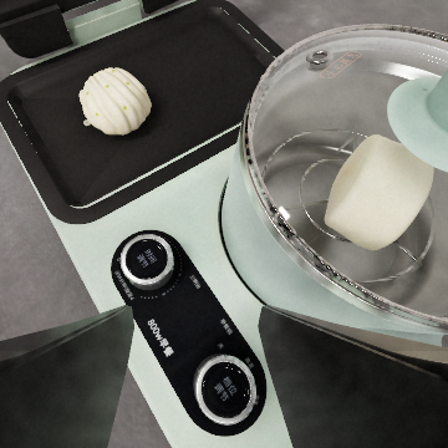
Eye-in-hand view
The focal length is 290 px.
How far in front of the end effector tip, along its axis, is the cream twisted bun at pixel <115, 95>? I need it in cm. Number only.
16.7
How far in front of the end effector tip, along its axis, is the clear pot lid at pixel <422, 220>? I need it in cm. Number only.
1.7
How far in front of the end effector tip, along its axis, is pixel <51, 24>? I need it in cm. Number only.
22.5
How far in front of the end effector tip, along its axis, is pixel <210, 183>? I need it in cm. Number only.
13.3
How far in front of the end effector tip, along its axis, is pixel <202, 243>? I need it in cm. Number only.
9.4
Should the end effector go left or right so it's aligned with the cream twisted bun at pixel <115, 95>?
left
